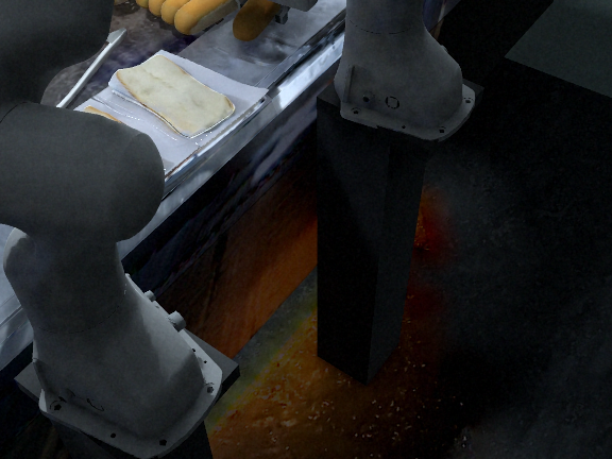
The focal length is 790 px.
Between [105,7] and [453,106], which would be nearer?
[105,7]

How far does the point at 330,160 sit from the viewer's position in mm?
1352

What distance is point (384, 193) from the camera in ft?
4.335

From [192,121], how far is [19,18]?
54.4 cm

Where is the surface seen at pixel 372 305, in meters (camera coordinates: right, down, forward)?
(0.132, 0.151, 1.579)

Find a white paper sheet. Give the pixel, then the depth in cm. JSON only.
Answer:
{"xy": [232, 87], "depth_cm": 125.2}

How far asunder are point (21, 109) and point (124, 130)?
9.0cm

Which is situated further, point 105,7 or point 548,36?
point 548,36

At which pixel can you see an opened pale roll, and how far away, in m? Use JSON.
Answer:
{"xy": [169, 80], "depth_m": 1.244}

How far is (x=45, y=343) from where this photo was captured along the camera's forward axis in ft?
2.769

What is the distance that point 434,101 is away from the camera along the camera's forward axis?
1156mm

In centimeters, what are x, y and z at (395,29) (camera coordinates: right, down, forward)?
(12.6, -28.2, 111.6)

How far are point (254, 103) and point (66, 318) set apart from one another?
52.6 centimetres

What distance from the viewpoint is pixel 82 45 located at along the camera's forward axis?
2.190 ft

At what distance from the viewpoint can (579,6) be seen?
2757mm

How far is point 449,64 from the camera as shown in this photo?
1180 millimetres

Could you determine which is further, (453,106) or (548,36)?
(548,36)

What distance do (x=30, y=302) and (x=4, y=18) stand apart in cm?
28.0

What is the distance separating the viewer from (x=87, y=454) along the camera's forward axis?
1.048m
